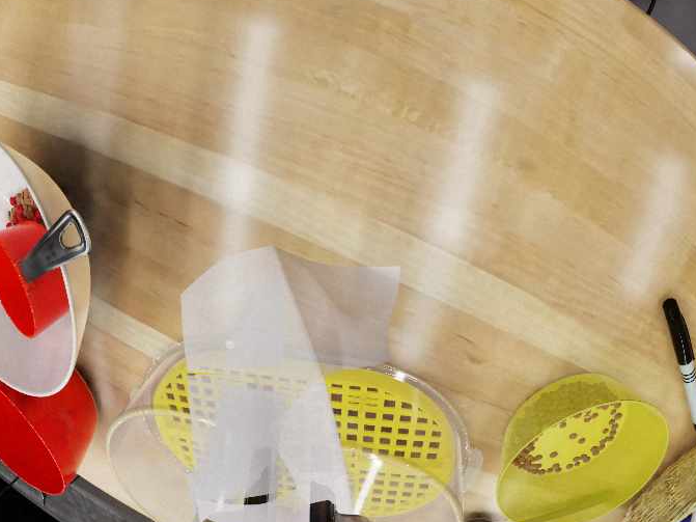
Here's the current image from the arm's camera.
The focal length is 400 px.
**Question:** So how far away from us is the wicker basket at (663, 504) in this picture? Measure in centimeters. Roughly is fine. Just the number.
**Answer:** 20

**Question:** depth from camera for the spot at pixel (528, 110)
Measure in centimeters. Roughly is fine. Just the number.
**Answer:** 18

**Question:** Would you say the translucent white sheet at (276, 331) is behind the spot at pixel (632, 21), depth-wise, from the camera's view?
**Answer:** No

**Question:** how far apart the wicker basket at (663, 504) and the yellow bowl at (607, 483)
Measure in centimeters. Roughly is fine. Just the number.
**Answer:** 7

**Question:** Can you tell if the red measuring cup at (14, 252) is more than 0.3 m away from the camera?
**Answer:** No

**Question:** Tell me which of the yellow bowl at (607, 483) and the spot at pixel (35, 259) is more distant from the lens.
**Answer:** yellow bowl at (607, 483)

